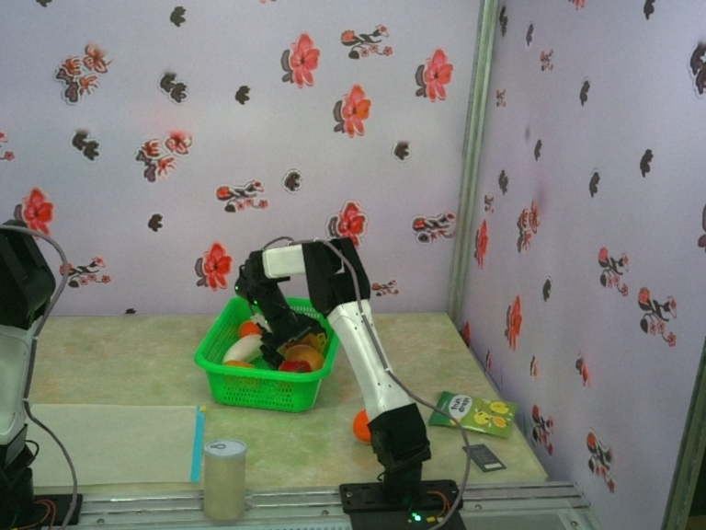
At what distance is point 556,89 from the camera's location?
5.285ft

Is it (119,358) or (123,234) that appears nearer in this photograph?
(119,358)

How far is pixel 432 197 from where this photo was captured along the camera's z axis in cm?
209.4

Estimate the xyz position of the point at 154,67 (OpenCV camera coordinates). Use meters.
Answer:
(-0.434, -0.432, 1.889)

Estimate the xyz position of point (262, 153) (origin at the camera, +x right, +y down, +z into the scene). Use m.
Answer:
(-0.209, -0.258, 1.992)

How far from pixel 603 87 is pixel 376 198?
75.4 centimetres

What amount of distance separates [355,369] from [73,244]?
0.886 meters

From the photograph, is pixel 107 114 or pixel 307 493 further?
pixel 107 114

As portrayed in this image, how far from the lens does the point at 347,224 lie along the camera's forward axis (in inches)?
82.08

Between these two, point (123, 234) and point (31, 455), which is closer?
point (31, 455)

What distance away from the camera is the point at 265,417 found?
64.88 inches

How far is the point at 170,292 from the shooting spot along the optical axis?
2.076 metres

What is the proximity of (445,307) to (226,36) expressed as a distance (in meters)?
0.855

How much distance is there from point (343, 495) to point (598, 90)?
31.22 inches

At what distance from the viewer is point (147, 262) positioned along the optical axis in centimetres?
204.1

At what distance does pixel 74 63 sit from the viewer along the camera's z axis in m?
1.860

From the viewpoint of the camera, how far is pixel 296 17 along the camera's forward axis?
1898 millimetres
